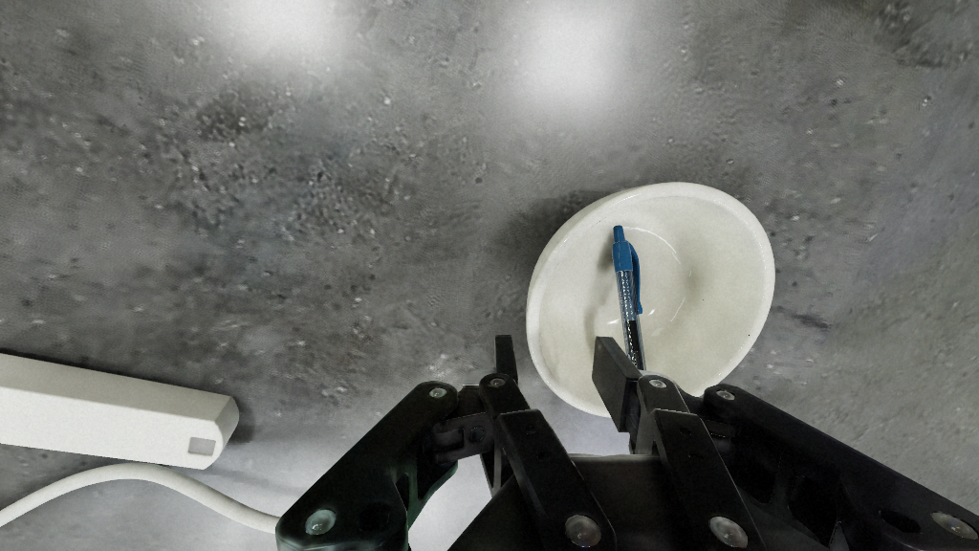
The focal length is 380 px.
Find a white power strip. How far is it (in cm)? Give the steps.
Pixel: (81, 424)
Endpoints: (106, 457), (121, 376)
Apparent span = sqrt((121 - 106)^2 + (457 - 376)^2) = 82 px
Physical span: about 4.6 cm
Distance = focal length * physical span / apparent span = 380 * 4.6 / 82 = 21.3 cm
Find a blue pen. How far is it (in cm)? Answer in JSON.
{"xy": [624, 248], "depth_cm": 22.4}
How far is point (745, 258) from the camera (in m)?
0.201
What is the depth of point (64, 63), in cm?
17.6
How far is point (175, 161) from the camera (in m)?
0.196
